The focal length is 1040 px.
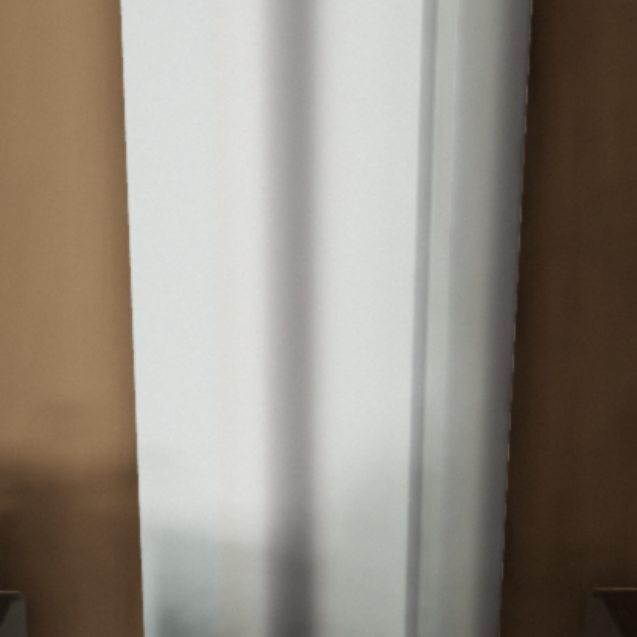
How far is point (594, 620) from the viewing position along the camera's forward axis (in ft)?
0.29

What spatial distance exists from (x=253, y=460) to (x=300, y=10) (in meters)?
0.04

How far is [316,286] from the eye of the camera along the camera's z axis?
0.08m

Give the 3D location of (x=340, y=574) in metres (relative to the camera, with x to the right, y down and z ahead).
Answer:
(0.002, 0.021, 0.087)

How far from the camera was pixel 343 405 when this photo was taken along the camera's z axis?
0.08 metres

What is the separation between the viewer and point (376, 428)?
0.08 m

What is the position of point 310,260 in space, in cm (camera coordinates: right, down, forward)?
(-0.1, -0.5, 8.1)

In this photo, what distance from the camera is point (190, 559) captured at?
92mm

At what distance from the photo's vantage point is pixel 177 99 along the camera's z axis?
8.2 centimetres

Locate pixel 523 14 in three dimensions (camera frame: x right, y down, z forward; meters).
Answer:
(0.015, -0.022, 0.074)

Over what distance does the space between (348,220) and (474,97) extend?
1.3 centimetres

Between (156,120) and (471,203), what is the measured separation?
2.6 centimetres

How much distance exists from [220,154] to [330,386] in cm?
2.0

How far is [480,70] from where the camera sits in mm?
75

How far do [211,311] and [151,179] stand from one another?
0.01 meters

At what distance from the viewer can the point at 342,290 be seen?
3.18 inches

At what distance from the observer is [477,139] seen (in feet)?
0.25
